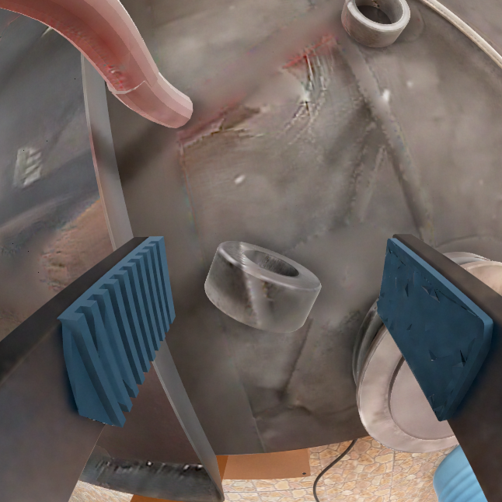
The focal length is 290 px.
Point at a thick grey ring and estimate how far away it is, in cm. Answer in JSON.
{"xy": [245, 288], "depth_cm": 9.4}
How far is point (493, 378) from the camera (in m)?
0.030
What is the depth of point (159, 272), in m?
0.069
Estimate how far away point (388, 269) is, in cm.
7.0
